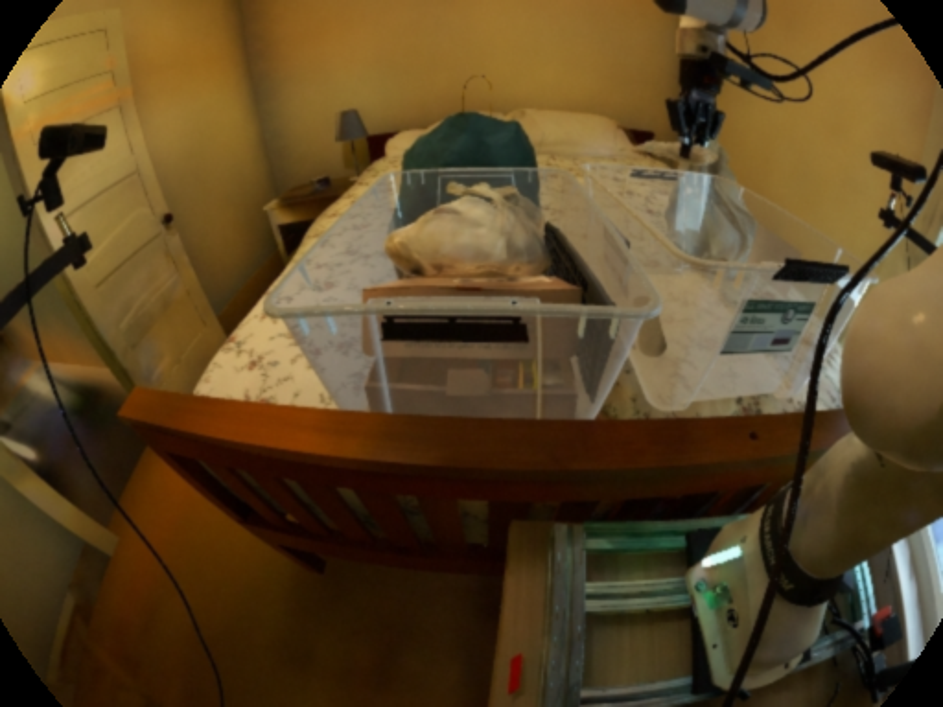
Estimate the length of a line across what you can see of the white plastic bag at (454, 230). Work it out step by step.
Real span ~ 27.6 cm
Opposite edges: (394, 231), (543, 229)
Apparent span = sqrt((543 - 394)**2 + (231 - 229)**2) = 149 px
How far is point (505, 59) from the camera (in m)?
1.727
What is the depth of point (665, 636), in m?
0.311
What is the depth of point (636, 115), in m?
1.864
